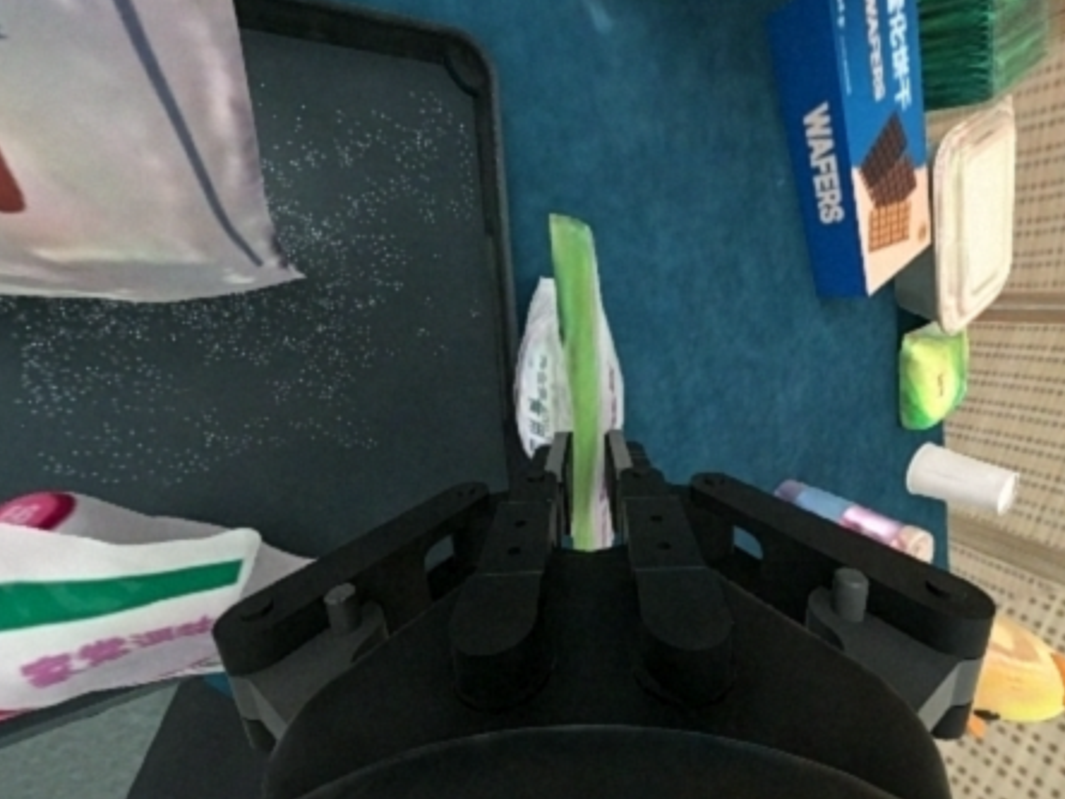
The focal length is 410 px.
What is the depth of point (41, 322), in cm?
15.6
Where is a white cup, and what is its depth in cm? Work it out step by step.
Pixel: (979, 476)
Edge pixels: (954, 503), (969, 458)
Apparent span = √((969 − 954)² + (503 − 458)²) = 47 px
True span ≈ 5.8 cm
Depth = focal length × true span / apparent span = 410 × 5.8 / 47 = 50.6 cm
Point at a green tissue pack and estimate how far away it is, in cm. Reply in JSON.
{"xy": [934, 368], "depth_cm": 42.8}
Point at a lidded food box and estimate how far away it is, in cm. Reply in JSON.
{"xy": [915, 281], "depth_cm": 40.1}
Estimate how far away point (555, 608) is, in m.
0.07
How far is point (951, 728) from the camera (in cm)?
6.6
